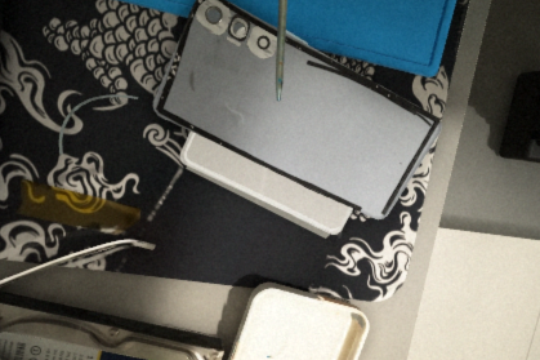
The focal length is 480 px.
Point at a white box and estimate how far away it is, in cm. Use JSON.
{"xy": [260, 182], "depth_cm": 28.9}
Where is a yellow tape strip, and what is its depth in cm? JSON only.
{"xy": [123, 217], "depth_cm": 29.0}
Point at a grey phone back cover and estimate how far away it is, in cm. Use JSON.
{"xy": [358, 137], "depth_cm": 28.8}
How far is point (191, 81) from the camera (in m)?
0.27
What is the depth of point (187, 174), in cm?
29.0
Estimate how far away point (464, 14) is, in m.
0.29
